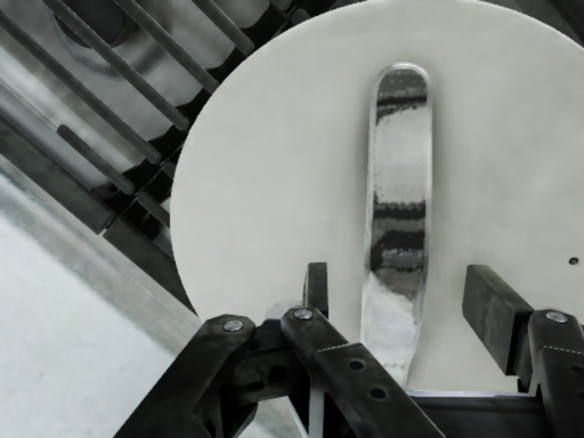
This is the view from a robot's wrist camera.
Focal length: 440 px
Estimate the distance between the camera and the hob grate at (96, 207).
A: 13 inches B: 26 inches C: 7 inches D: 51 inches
A: 13 inches
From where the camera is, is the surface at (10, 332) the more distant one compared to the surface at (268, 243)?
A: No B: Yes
B: Yes
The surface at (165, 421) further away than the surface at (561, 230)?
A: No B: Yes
A: No
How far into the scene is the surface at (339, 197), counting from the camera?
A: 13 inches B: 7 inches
B: 7 inches
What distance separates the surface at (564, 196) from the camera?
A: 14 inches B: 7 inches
B: 7 inches
